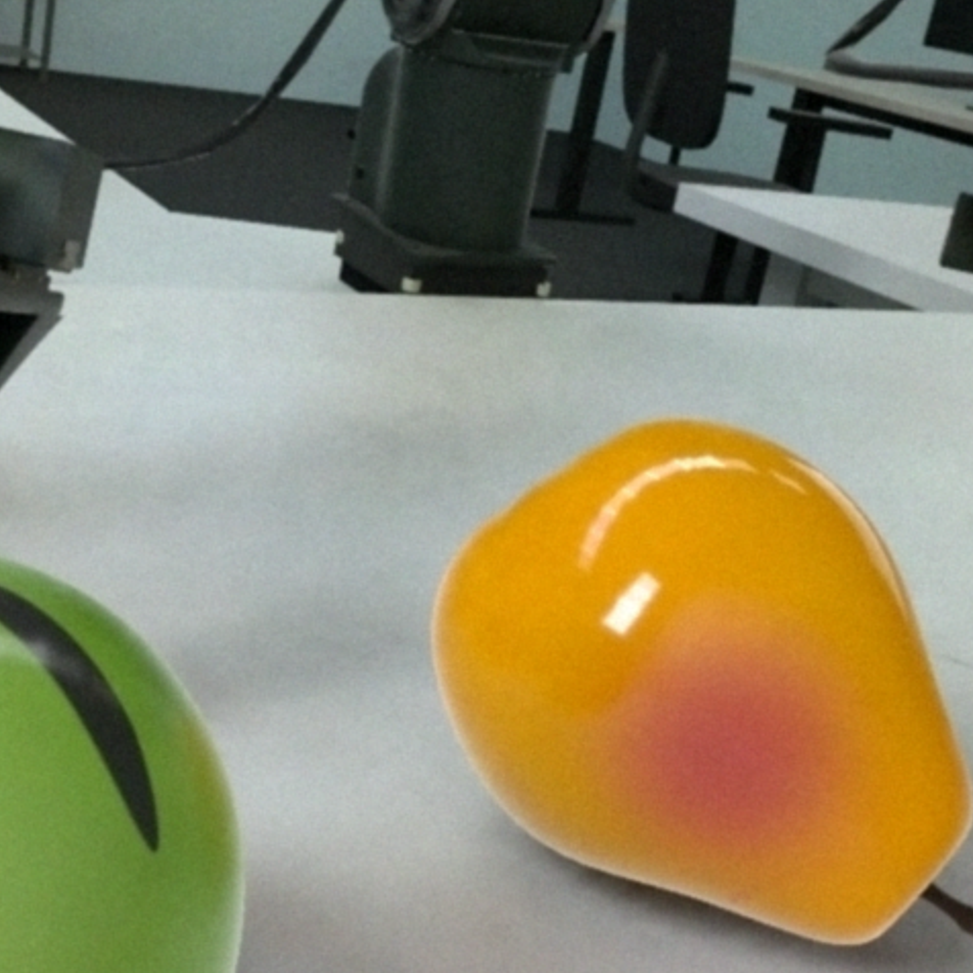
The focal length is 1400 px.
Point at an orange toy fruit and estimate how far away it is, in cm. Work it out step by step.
Position in the image: (728, 665)
Edge pixels: (607, 441), (768, 923)
Size in pixels = √((768 - 607)² + (923 - 441)²) = 508 px
Physical size ≈ 7.8 cm
Distance from the camera = focal length · physical size / size in pixels = 1400 · 7.8 / 508 = 21.5 cm
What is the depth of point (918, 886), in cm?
20.9
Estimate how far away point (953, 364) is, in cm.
66.5
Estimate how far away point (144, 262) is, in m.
0.650
